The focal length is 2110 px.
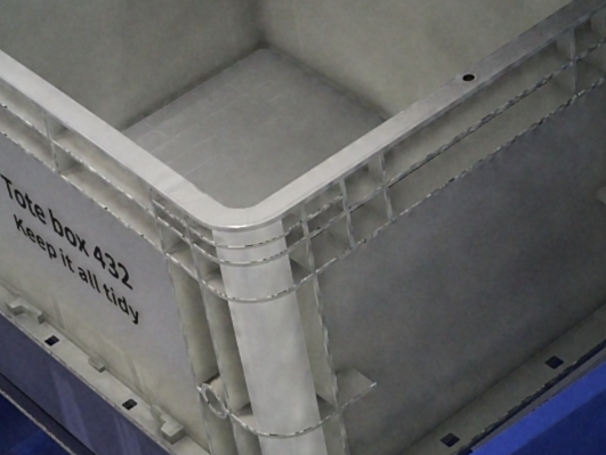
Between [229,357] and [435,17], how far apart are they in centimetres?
32.0

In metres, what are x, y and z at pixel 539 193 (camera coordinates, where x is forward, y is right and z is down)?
(1.119, 0.125, -0.018)

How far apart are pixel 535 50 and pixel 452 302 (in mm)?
155

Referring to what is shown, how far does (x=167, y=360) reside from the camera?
1140 mm

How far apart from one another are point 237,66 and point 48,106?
1.353ft

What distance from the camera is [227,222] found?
3.142 ft

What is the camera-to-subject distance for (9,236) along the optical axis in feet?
4.062

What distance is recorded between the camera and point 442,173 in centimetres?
103.6

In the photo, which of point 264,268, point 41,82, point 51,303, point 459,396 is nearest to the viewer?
point 264,268

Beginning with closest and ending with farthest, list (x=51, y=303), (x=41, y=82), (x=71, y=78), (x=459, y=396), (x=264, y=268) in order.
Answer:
(x=264, y=268) → (x=41, y=82) → (x=459, y=396) → (x=51, y=303) → (x=71, y=78)

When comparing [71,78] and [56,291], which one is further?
[71,78]

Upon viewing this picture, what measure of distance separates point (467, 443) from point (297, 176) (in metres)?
0.269

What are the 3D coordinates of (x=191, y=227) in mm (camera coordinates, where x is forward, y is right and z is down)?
(980, -52, 0)

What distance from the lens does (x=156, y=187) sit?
0.985m

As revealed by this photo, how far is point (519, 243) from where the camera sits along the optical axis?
1.127 meters

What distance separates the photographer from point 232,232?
957 mm

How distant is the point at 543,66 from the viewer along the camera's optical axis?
3.451ft

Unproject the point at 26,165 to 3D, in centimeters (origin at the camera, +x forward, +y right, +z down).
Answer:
(115.6, -15.1, -3.4)

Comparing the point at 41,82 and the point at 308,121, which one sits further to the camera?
the point at 308,121

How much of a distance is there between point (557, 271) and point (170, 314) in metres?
0.219

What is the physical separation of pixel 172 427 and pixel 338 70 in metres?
0.328

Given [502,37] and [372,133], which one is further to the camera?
[502,37]

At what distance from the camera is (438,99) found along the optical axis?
1005 millimetres
